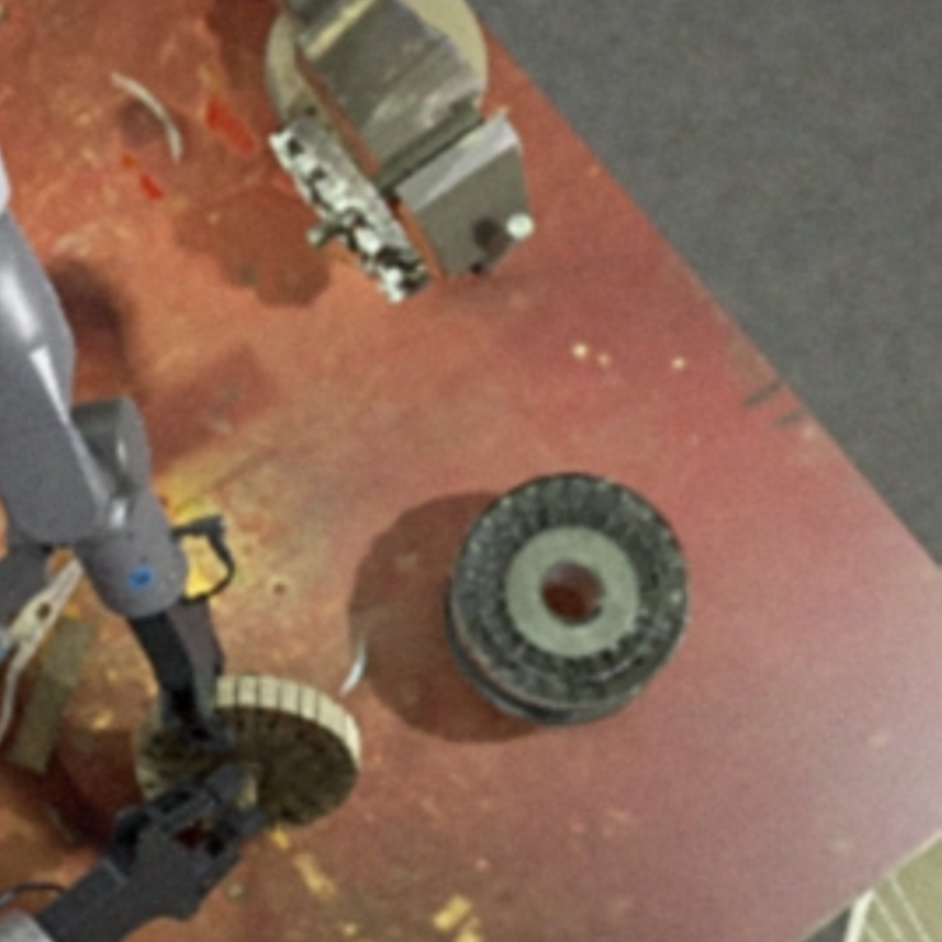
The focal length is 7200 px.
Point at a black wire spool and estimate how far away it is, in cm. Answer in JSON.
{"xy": [572, 674], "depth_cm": 425.4}
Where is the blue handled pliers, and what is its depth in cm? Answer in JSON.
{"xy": [26, 625], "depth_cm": 437.6}
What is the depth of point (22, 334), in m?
3.948
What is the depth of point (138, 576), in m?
4.069
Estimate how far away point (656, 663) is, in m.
4.249
